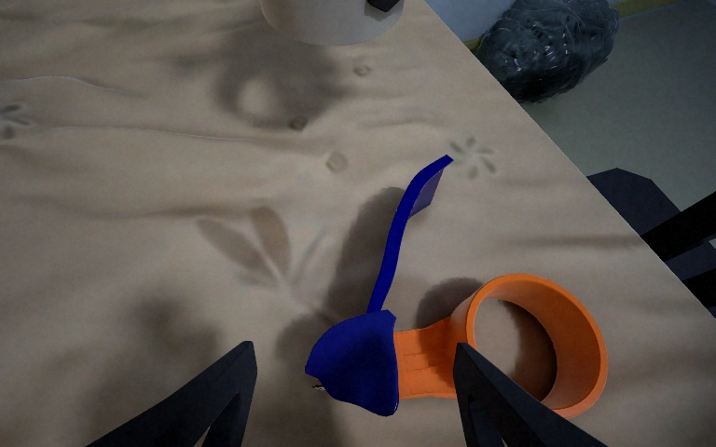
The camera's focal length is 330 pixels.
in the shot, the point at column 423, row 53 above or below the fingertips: above
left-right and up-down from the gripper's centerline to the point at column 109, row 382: 14 cm to the left / 7 cm down
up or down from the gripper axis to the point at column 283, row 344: down
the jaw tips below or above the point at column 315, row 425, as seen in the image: above
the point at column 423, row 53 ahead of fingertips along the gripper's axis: 30 cm
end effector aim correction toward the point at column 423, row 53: 7 cm to the right / 11 cm up
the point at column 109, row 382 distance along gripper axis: 5 cm
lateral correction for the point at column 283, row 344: left
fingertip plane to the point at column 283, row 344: 7 cm
